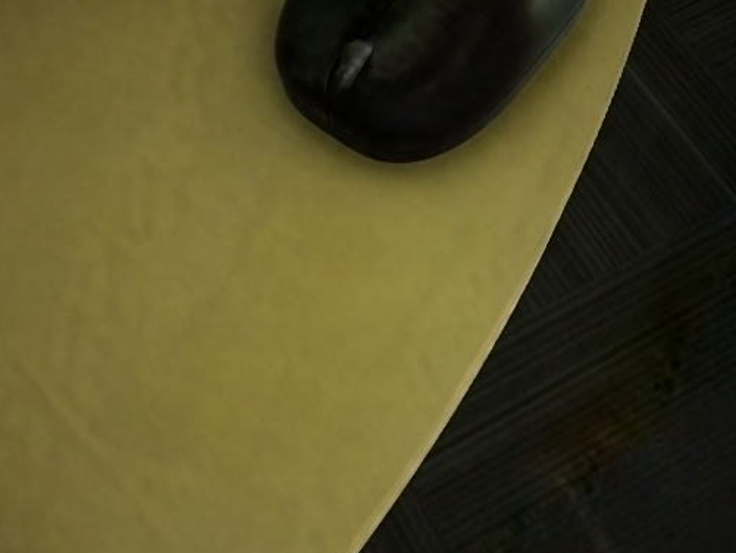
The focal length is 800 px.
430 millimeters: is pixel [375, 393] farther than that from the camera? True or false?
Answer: false
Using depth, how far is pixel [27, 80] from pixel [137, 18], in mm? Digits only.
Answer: 33
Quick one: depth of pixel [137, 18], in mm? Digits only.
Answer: 214
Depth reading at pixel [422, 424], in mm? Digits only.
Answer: 173
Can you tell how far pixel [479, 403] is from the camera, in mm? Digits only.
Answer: 906
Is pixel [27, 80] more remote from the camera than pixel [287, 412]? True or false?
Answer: true
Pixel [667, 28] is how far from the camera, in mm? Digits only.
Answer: 1085
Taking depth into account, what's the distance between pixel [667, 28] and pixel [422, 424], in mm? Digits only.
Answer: 1058
